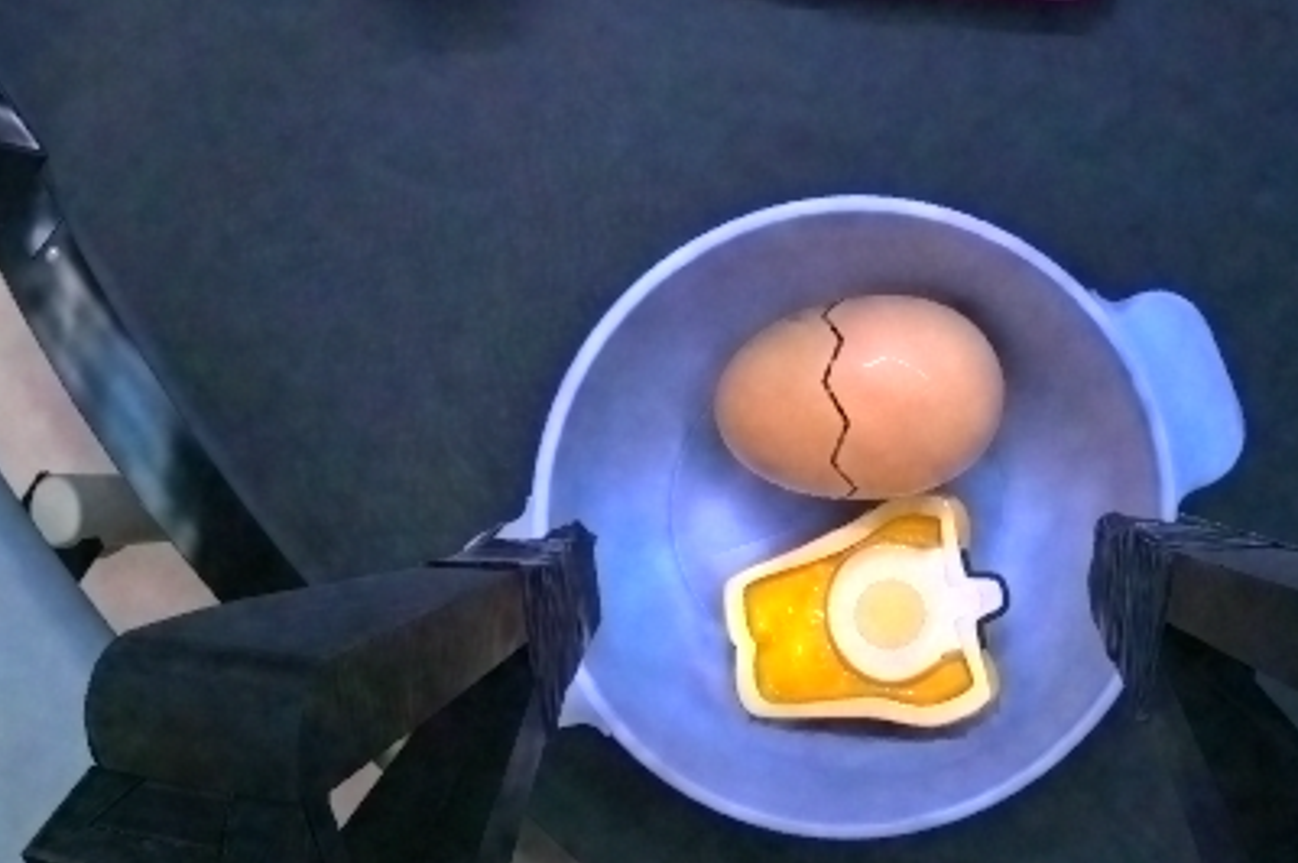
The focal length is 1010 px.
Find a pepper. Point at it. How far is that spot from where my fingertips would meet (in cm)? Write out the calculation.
Where the fingertips would meet: pixel (845, 546), depth ≈ 14.1 cm
Pepper: pixel (881, 608), depth ≈ 20.7 cm
Forward = object depth - fingertip depth = 20.7 - 14.1 = 6.6 cm
Right of the fingertips ≈ 1.0 cm
Down from the fingertips ≈ 2.4 cm
Straight-line distance = √(forward² + right² + down²) = √(6.6² + 1.0² + 2.4²) = 7.1 cm
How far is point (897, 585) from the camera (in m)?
0.208
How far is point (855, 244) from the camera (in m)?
0.205
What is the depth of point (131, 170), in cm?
23.2
